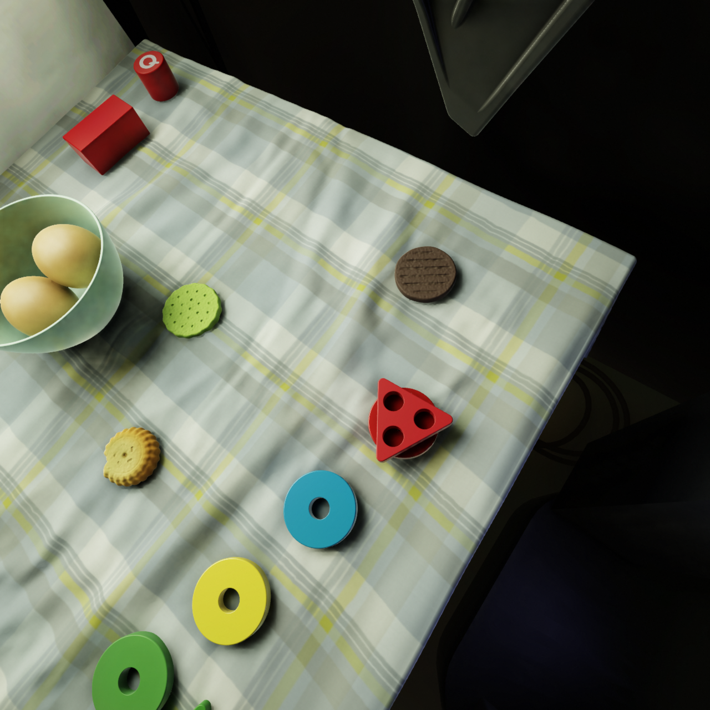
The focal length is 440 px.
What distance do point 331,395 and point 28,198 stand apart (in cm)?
26.1

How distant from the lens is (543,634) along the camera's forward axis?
0.701 m

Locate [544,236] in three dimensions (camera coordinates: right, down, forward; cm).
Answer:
(13.9, -8.6, 32.1)

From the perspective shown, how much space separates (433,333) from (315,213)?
13.9cm

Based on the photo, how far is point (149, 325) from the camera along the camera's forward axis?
1.085 feet

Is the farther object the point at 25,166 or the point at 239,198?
the point at 25,166

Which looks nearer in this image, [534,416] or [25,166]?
[534,416]

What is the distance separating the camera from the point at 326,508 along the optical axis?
274mm

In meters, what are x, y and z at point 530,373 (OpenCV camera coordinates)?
(0.112, 0.012, 0.282)

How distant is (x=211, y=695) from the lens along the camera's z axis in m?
0.245

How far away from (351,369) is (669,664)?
2.489 ft

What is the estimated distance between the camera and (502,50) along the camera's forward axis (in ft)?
0.384

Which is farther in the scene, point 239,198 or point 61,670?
point 239,198

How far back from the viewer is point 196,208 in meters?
0.368

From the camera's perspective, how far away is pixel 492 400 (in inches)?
11.15

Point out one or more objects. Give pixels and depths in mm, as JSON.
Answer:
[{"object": "dark brown cookie", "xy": [425, 275], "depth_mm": 315}, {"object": "round cookie", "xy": [131, 444], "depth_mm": 291}, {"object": "red block", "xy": [107, 142], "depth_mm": 382}, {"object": "red triangle", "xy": [404, 424], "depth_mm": 269}, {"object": "blue disc", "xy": [344, 497], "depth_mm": 267}, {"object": "yellow disc", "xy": [251, 575], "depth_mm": 258}]

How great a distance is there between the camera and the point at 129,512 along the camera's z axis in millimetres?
286

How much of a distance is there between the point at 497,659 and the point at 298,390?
0.659 meters
